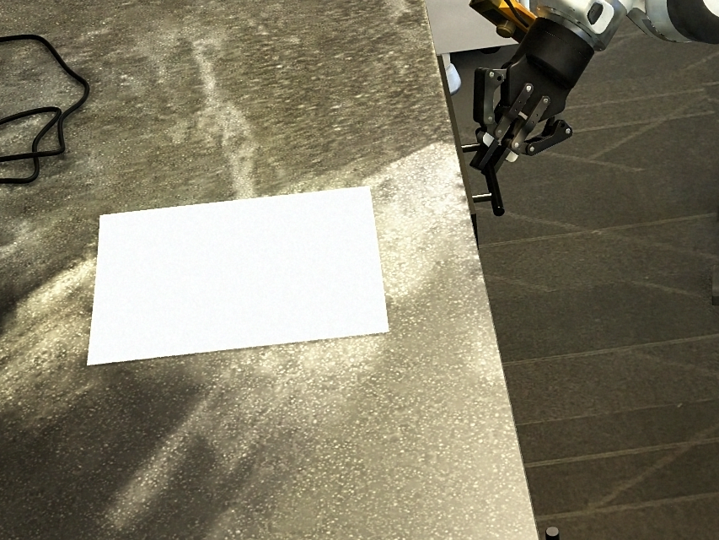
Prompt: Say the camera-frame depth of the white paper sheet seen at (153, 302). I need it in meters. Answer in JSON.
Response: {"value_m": 1.60}

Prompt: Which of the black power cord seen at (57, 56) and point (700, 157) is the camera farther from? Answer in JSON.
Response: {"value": "point (700, 157)"}

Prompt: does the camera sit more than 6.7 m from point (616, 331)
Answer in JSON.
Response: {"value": false}

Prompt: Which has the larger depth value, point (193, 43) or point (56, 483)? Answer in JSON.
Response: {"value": "point (193, 43)"}

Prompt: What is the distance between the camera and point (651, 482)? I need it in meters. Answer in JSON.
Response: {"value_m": 2.55}

